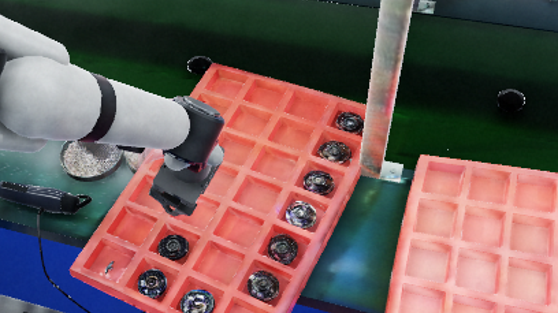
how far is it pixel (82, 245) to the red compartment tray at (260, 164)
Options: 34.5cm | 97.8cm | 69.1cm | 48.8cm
34.5cm
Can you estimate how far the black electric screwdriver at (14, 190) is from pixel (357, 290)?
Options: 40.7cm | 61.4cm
61.4cm
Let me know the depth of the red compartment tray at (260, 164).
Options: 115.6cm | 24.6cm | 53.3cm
115.6cm
